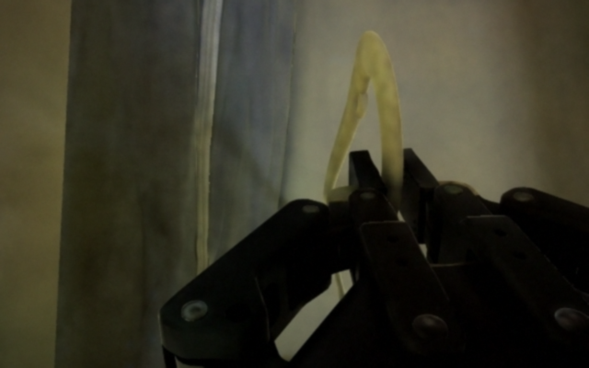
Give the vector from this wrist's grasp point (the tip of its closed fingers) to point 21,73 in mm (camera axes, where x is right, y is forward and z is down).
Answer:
(-157, 17, -45)

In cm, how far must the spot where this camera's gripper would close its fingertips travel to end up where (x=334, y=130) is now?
52.1

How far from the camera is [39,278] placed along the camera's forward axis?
0.190 meters

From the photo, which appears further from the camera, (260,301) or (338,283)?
(338,283)

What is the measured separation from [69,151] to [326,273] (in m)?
0.236

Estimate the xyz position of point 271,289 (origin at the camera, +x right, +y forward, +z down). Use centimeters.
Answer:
(-0.6, 11.0, 2.7)

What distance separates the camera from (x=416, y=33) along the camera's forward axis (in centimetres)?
69.0

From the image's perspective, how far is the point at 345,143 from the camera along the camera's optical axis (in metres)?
0.256

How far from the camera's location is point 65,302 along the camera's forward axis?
0.981 ft

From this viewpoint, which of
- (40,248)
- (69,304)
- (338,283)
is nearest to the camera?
(40,248)

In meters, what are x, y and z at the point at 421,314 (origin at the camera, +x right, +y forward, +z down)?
(0.023, 0.078, 0.024)

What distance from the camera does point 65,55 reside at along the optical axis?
22.1 cm

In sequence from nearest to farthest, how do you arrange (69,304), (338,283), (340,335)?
1. (340,335)
2. (69,304)
3. (338,283)

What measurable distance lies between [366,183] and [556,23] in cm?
67.8

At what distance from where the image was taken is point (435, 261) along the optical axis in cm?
13.4

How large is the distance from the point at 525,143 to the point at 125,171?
0.558 meters

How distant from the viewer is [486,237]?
0.099 metres

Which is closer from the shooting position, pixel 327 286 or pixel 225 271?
pixel 225 271

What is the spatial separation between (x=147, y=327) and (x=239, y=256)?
30.9 centimetres

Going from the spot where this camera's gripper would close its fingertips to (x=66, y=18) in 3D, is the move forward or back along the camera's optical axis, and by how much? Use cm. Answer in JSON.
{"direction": "forward", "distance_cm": 5.0}

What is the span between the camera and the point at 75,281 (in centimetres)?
30.3

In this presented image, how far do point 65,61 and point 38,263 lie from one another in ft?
0.340

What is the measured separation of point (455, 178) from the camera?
639mm

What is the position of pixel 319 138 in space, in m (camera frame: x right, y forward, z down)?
(0.041, 0.689, -0.074)

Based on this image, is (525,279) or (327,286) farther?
(327,286)

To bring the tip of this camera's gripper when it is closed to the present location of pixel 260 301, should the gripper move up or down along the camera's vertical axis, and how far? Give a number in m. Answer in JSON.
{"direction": "down", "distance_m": 0.028}
